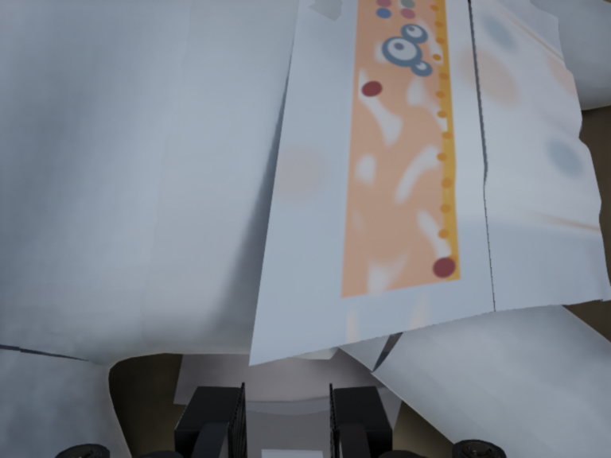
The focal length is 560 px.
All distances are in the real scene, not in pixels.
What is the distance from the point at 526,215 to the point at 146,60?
12.7 centimetres

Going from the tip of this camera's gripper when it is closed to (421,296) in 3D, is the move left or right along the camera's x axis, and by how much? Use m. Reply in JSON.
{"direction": "right", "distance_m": 0.031}

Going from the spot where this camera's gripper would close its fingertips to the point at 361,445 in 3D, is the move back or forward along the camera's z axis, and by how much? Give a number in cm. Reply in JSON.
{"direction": "back", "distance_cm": 2.7}

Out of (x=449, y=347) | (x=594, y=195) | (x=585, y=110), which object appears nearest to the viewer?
(x=449, y=347)

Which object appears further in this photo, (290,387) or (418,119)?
(290,387)

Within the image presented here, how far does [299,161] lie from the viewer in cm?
15.3

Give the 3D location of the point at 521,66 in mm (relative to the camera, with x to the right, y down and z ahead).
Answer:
(74, -55, 192)

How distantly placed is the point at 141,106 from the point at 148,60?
0.73 inches

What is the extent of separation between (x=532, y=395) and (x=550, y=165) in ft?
0.227

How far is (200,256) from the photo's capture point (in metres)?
0.169

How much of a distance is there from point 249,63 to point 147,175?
4.7cm

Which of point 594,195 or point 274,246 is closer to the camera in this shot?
point 274,246

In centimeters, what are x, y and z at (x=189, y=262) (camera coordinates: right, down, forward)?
(-3.5, 1.0, 16.9)

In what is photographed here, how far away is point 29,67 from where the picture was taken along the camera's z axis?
7.23 inches

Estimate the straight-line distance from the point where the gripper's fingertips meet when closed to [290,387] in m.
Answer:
0.131

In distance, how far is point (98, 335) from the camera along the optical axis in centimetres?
17.8

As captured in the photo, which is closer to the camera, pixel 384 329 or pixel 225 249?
pixel 384 329

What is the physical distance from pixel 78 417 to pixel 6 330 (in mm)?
35

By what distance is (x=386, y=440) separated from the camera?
0.284ft

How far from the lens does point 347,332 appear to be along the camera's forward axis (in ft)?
0.425

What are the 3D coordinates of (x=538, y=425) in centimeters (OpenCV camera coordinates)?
(6.6, 5.6, 16.0)

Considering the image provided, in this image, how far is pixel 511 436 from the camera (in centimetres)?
16.3

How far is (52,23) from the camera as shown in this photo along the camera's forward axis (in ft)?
0.626

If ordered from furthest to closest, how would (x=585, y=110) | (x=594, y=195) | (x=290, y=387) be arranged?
(x=585, y=110) → (x=290, y=387) → (x=594, y=195)

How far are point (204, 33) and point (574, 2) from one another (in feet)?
0.572

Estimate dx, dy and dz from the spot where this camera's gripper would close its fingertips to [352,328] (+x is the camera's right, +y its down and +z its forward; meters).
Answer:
(0.014, -0.013, 0.022)

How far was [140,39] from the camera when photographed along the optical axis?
18.7cm
